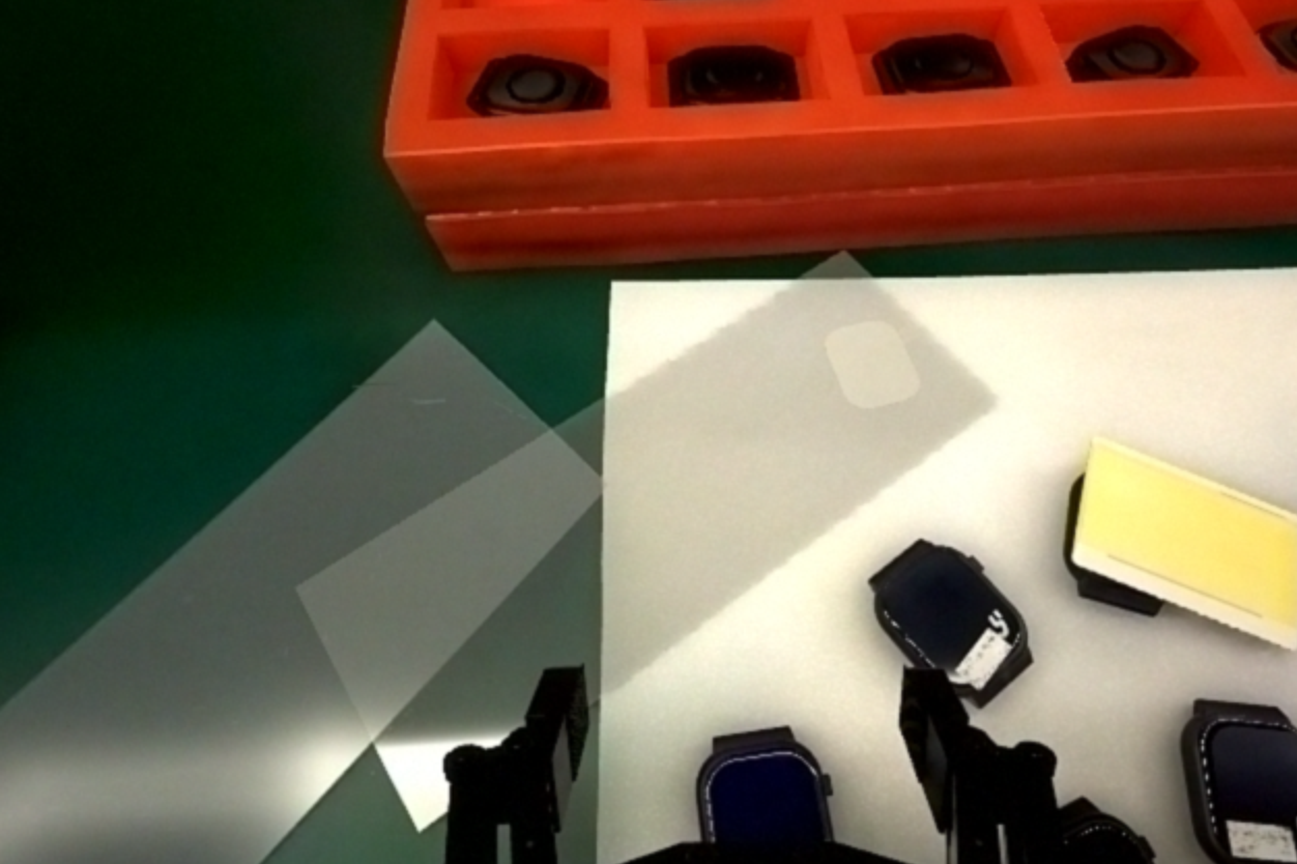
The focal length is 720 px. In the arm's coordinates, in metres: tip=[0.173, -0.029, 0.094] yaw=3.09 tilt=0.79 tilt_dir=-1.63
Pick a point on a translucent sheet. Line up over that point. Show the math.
Translucent sheet: pixel (179, 811)
Where the gripper would land: (733, 722)
Error right in the image ≈ -0.182 m
Error up in the image ≈ -0.027 m
Image right, in the arm's axes = (cos(yaw), sin(yaw)) = (cos(3.09), sin(3.09)) = (-0.999, 0.052)
Image up, in the arm's axes = (-sin(yaw), cos(yaw)) = (-0.052, -0.999)
Move = error right × image right + error up × image up = -0.182 × (-0.999, 0.052) + (-0.027) × (-0.052, -0.999) = (0.183, 0.018) m
New position = tip + move = (0.173, -0.029) + (0.183, 0.018) = (0.356, -0.011) m
Distance to move = √(0.183² + 0.018²) = 0.184 m
Lined up before moving (within 0.02 m)? 0.184 ≥ 0.02, so no
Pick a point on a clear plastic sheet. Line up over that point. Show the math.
Clear plastic sheet: pixel (674, 487)
Where the gripper would land: (733, 722)
Error right in the image ≈ -0.023 m
Error up in the image ≈ 0.087 m
Image right, in the arm's axes = (cos(yaw), sin(yaw)) = (cos(3.09), sin(3.09)) = (-0.999, 0.052)
Image up, in the arm's axes = (-sin(yaw), cos(yaw)) = (-0.052, -0.999)
Move = error right × image right + error up × image up = -0.023 × (-0.999, 0.052) + 0.087 × (-0.052, -0.999) = (0.018, -0.088) m
New position = tip + move = (0.173, -0.029) + (0.018, -0.088) = (0.191, -0.117) m
Distance to move = √(0.018² + (-0.088)²) = 0.090 m
Lined up before moving (within 0.02 m)? 0.090 ≥ 0.02, so no
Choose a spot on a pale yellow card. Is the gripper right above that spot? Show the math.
Pale yellow card: pixel (1217, 572)
Where the gripper would land: (733, 722)
Error right in the image ≈ 0.172 m
Error up in the image ≈ 0.049 m
Image right, in the arm's axes = (cos(yaw), sin(yaw)) = (cos(3.09), sin(3.09)) = (-0.999, 0.052)
Image up, in the arm's axes = (-sin(yaw), cos(yaw)) = (-0.052, -0.999)
Move = error right × image right + error up × image up = 0.172 × (-0.999, 0.052) + 0.049 × (-0.052, -0.999) = (-0.174, -0.040) m
New position = tip + move = (0.173, -0.029) + (-0.174, -0.040) = (-0.001, -0.069) m
Distance to move = √((-0.174)² + (-0.040)²) = 0.179 m
Lined up (within 0.02 m)? 0.179 ≥ 0.02, so no
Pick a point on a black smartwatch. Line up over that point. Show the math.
Black smartwatch: pixel (1248, 755)
Where the gripper would land: (733, 722)
Error right in the image ≈ 0.166 m
Error up in the image ≈ -0.010 m
Image right, in the arm's axes = (cos(yaw), sin(yaw)) = (cos(3.09), sin(3.09)) = (-0.999, 0.052)
Image up, in the arm's axes = (-sin(yaw), cos(yaw)) = (-0.052, -0.999)
Move = error right × image right + error up × image up = 0.166 × (-0.999, 0.052) + (-0.010) × (-0.052, -0.999) = (-0.165, 0.019) m
New position = tip + move = (0.173, -0.029) + (-0.165, 0.019) = (0.008, -0.010) m
Distance to move = √((-0.165)² + 0.019²) = 0.166 m
Lined up before moving (within 0.02 m)? 0.166 ≥ 0.02, so no
